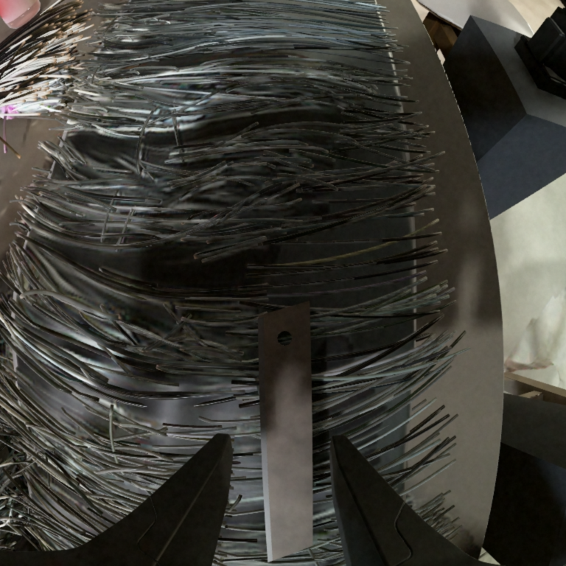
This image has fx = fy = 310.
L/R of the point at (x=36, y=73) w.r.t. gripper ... Left
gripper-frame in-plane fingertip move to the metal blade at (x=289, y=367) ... 0.2 centimeters to the right / 1.7 centimeters up
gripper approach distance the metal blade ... 2.2 centimeters
